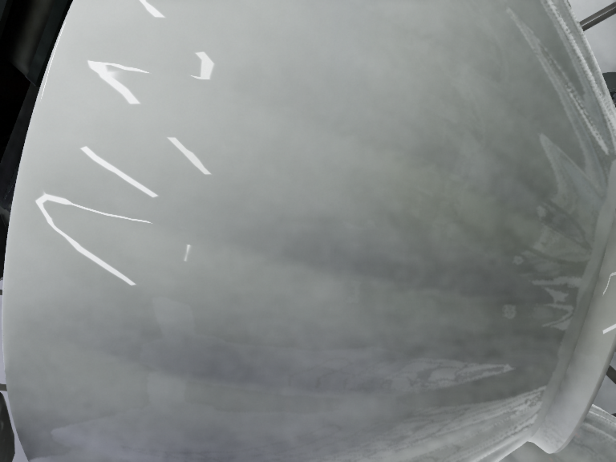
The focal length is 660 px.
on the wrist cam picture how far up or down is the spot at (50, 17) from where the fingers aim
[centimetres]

up: 2.8

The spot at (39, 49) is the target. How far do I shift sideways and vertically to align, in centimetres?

left: 6.8, up: 2.0

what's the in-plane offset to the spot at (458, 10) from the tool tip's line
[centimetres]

right: 1.4, up: 4.6

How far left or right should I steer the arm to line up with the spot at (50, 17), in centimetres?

left: 6.3

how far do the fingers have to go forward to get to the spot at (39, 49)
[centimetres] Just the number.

9.7

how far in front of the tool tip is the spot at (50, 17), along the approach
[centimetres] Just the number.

9.5

